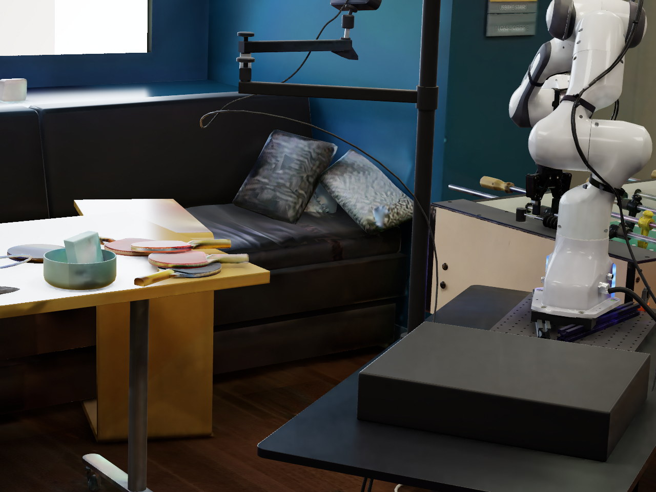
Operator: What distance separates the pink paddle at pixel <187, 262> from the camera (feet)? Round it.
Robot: Approx. 12 ft.
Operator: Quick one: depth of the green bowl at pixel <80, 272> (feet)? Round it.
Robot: Approx. 12 ft.
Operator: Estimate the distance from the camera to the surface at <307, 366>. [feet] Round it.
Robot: Approx. 18 ft.
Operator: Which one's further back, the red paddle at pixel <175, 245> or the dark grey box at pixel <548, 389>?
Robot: The red paddle.
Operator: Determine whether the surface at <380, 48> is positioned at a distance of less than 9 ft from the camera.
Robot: No.
